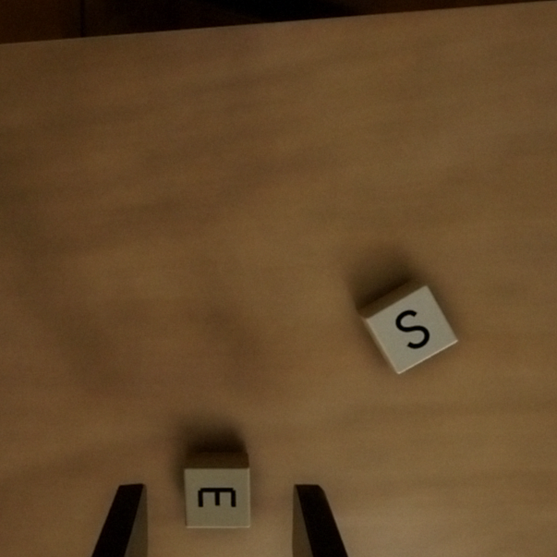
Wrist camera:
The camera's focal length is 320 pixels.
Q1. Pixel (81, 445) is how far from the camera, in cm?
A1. 9.7

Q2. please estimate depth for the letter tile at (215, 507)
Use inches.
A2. 3.9

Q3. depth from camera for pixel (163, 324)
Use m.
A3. 0.094

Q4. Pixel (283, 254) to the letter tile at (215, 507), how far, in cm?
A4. 7.5

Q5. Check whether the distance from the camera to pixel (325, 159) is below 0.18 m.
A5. Yes.

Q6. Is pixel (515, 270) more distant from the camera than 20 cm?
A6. No.

